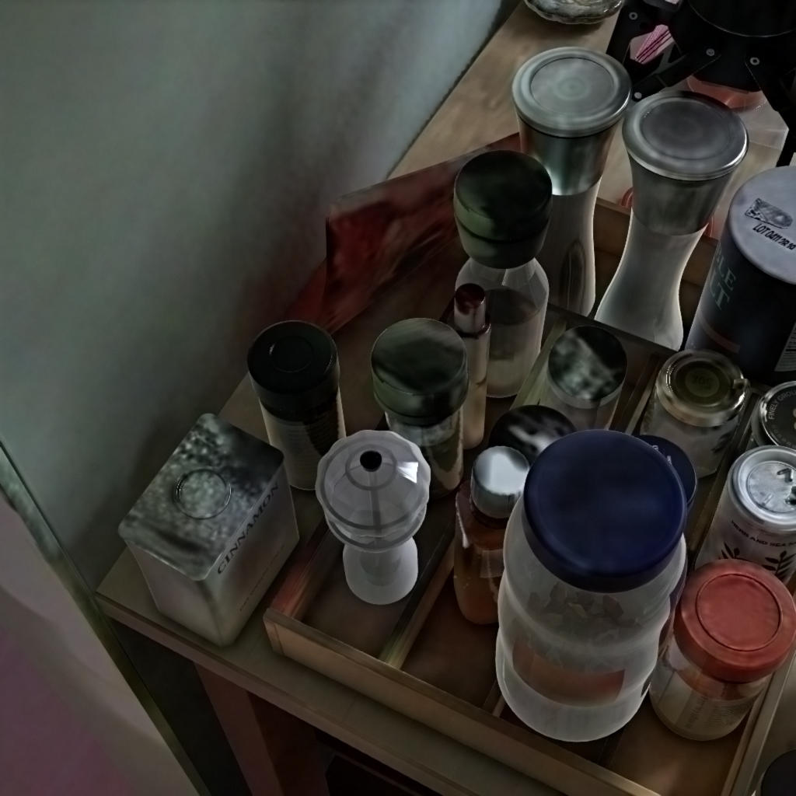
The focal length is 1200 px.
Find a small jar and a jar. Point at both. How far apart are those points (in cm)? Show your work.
Small jar: at (710, 404), depth ≈ 67.9 cm
Jar: at (603, 528), depth ≈ 46.8 cm
Difference in the image plane ≈ 10.8 cm
Depth difference = 67.9 − 46.8 = 21.1 cm
Total distance = √(difference in the image plane² + depth difference²) = √(10.8² + 21.1²) = 23.7 cm
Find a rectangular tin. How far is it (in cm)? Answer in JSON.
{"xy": [209, 581], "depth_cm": 61.4}
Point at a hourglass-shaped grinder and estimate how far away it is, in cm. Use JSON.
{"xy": [675, 191], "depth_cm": 64.2}
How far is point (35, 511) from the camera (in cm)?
61.2
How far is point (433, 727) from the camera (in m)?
0.665
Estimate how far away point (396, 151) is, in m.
0.892
